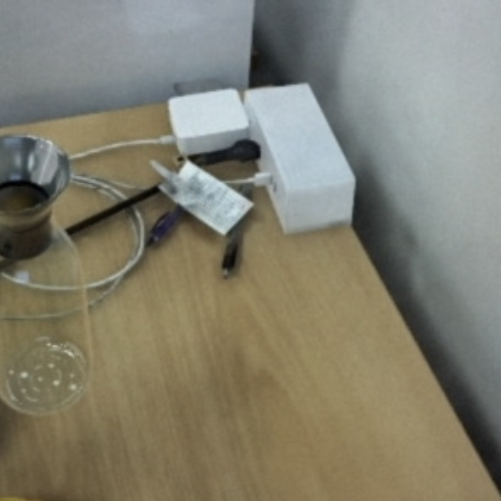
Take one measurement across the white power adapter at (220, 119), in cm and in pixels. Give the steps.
Real size ~ 8.5 cm
Opposite edges: (172, 127), (247, 115)
Apparent size = sqrt((247 - 172)**2 + (127 - 115)**2) = 76 px
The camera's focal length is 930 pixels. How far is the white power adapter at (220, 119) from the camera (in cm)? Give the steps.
Distance from the camera = focal length * real size / apparent size = 930 * 8.5 / 76 = 104.0 cm
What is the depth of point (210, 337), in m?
0.890
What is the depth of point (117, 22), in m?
1.058
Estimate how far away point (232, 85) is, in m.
1.175
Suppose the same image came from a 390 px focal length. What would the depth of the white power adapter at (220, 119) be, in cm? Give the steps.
Distance from the camera = focal length * real size / apparent size = 390 * 8.5 / 76 = 43.6 cm
